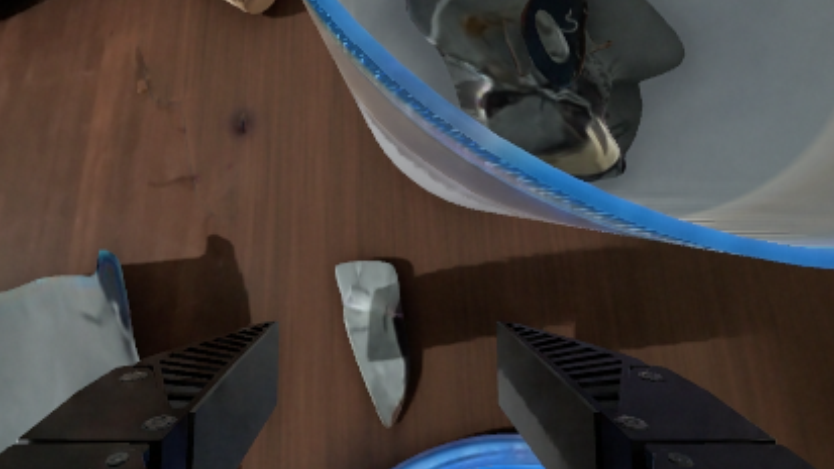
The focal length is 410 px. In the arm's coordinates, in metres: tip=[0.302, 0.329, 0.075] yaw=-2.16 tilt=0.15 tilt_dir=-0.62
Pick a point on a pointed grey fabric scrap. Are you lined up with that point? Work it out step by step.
Pointed grey fabric scrap: pixel (386, 360)
Where the gripper would land: (386, 345)
Error right in the image ~ 0.000 m
Error up in the image ~ -0.006 m
Image right, in the arm's axes = (cos(yaw), sin(yaw)) = (cos(-2.16), sin(-2.16)) = (-0.556, -0.831)
Image up, in the arm's axes = (-sin(yaw), cos(yaw)) = (0.831, -0.556)
Move = error right * image right + error up * image up = 0.000 * (-0.556, -0.831) + (-0.006) * (0.831, -0.556) = (-0.005, 0.003) m
Target = tip + move = (0.302, 0.329) + (-0.005, 0.003) = (0.297, 0.332) m
Distance to move = sqrt((-0.005)**2 + 0.003**2) = 0.006 m
Lined up (within 0.02 m)? 0.006 < 0.02, so yes
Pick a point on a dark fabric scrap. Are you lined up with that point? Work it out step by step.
Dark fabric scrap: pixel (572, 25)
Where the gripper would land: (386, 345)
Error right in the image ~ 0.077 m
Error up in the image ~ 0.126 m
Image right, in the arm's axes = (cos(yaw), sin(yaw)) = (cos(-2.16), sin(-2.16)) = (-0.556, -0.831)
Image up, in the arm's axes = (-sin(yaw), cos(yaw)) = (0.831, -0.556)
Move = error right * image right + error up * image up = 0.077 * (-0.556, -0.831) + 0.126 * (0.831, -0.556) = (0.062, -0.134) m
Target = tip + move = (0.302, 0.329) + (0.062, -0.134) = (0.364, 0.195) m
Distance to move = sqrt(0.062**2 + (-0.134)**2) = 0.148 m
Lined up (within 0.02 m)? 0.148 >= 0.02, so no
